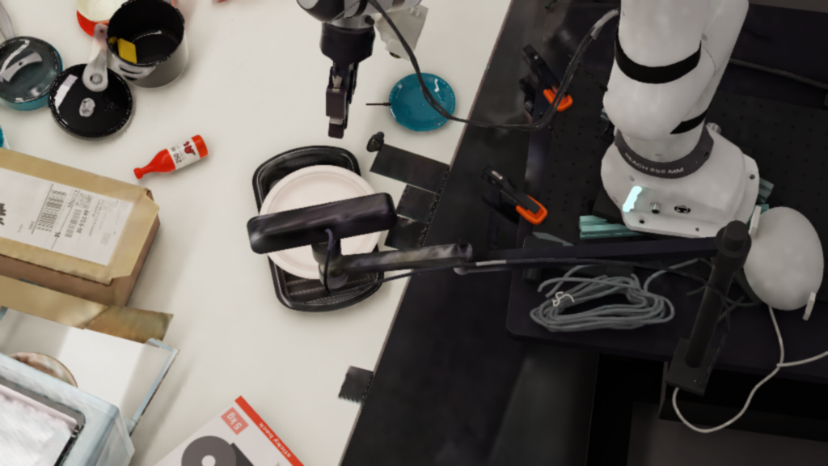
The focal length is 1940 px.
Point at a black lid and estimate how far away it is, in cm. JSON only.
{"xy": [78, 87], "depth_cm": 284.5}
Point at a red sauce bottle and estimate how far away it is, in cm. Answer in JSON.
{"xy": [192, 146], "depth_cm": 280.9}
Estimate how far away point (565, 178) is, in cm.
282.1
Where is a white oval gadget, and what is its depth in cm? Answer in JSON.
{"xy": [780, 258], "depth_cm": 266.2}
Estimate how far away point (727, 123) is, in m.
2.858
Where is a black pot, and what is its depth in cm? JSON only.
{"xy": [148, 19], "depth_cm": 290.4}
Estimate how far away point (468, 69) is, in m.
2.901
